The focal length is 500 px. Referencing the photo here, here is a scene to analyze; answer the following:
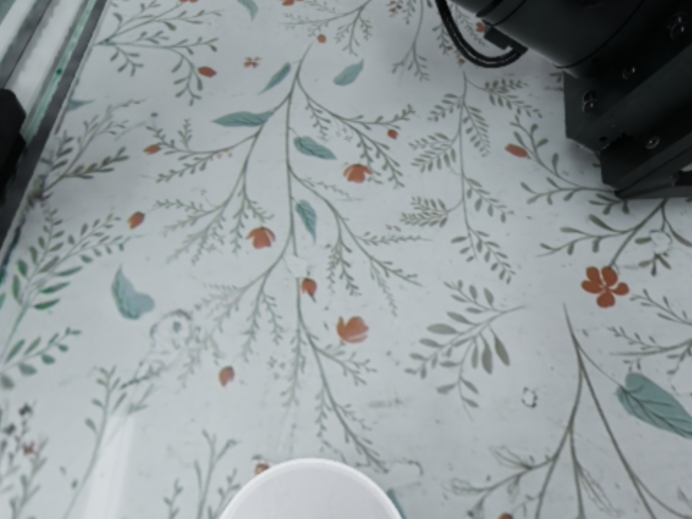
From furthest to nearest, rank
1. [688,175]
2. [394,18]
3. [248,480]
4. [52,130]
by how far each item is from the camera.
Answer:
[394,18] > [52,130] > [688,175] > [248,480]

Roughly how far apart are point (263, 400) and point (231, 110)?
0.153 metres

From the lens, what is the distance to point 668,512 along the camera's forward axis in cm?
16.2

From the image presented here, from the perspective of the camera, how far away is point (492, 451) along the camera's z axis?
0.169 metres

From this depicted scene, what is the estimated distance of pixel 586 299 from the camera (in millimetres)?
203

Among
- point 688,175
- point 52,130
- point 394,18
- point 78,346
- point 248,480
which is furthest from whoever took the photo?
point 394,18

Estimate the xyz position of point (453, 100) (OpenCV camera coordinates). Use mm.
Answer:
(56, -84, 266)

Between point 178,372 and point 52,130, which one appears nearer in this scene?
point 178,372

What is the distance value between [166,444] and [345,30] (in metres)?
0.246

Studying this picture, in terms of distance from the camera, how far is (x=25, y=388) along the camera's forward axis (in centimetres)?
17.1

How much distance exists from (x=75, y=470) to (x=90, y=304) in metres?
0.061

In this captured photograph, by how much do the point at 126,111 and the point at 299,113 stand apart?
8.9cm

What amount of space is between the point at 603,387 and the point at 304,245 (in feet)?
0.406

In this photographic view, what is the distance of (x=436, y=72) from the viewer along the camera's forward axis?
278 mm

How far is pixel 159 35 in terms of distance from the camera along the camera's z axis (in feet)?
0.941

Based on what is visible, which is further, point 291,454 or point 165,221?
point 165,221

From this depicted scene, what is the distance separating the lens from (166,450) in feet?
0.534

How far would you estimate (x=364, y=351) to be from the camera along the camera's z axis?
18.6cm

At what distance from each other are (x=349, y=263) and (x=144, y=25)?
0.205 meters

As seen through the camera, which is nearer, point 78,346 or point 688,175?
point 78,346

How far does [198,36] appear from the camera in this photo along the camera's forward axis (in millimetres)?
288

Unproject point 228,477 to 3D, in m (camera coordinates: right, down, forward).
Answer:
(-0.038, 0.070, 0.159)

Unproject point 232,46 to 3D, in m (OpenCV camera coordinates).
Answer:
(-0.066, -0.122, 0.284)
